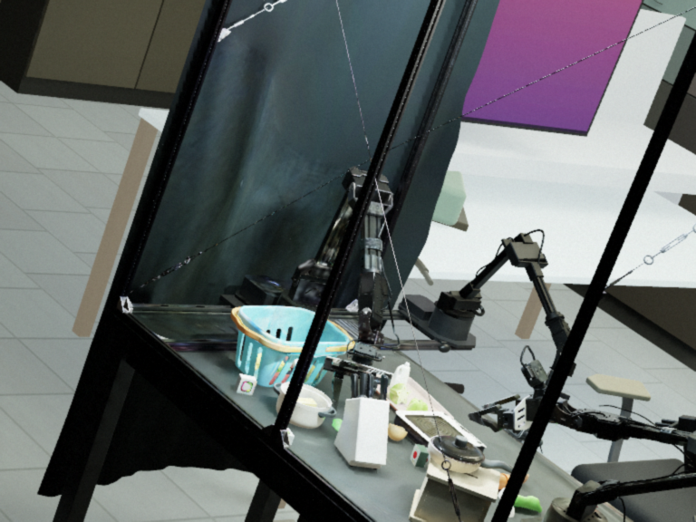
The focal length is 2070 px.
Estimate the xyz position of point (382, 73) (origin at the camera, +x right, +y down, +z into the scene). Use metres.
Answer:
(0.083, -0.447, 4.939)

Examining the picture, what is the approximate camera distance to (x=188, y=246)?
4743mm

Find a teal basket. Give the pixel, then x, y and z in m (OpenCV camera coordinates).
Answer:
(285, 317), at (-0.143, 0.128, 4.680)

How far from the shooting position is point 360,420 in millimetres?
4298

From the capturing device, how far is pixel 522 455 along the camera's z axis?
3.778 meters

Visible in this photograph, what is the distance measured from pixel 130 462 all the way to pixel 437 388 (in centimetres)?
78.3

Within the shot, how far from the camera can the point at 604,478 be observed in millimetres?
5633

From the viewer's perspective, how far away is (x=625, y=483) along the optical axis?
13.656 feet

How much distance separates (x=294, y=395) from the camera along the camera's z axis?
421.9cm

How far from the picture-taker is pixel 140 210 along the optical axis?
459.5 cm

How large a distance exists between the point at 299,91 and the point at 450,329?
29.96 inches

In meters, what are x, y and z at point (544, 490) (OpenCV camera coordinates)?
(0.431, 0.505, 4.544)

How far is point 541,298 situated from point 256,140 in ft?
2.610

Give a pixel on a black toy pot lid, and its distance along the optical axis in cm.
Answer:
[450, 446], 418.3 cm

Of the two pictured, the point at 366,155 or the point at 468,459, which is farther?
the point at 366,155

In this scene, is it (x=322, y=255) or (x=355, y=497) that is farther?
(x=322, y=255)

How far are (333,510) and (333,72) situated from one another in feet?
3.970

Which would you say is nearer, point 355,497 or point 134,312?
point 355,497

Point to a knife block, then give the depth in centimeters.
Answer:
[370,434], 430.5 centimeters

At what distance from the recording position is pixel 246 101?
4.630 meters
